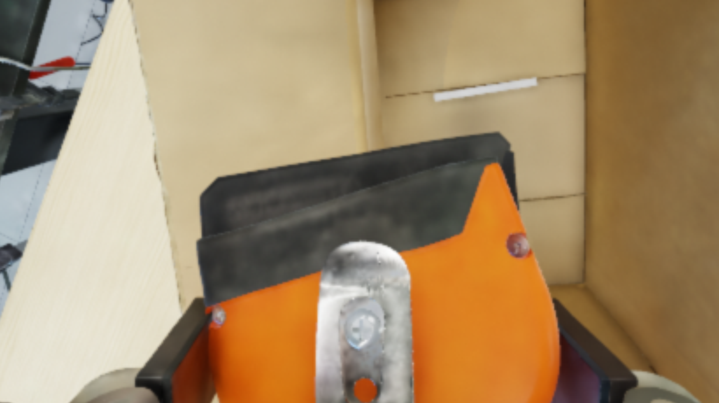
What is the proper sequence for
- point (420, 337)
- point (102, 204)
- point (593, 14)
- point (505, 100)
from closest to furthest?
point (420, 337)
point (593, 14)
point (505, 100)
point (102, 204)

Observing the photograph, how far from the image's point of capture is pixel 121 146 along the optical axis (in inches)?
20.46

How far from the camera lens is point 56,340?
1.970 ft

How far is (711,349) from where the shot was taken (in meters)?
0.313

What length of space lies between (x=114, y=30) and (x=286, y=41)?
15.01 inches

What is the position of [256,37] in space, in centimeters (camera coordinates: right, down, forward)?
(-4.3, -6.8, 19.0)

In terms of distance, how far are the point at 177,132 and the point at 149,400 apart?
119 millimetres

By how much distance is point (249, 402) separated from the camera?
106 millimetres

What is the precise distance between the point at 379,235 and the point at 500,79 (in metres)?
0.411

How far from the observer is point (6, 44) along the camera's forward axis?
466 millimetres

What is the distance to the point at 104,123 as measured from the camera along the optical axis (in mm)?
513

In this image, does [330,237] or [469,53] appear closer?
[330,237]

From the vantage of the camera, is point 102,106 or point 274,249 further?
point 102,106

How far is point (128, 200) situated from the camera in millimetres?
539

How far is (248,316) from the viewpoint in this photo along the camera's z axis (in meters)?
0.108

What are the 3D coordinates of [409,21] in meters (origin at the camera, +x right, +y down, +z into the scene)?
(0.049, -0.180, 0.458)
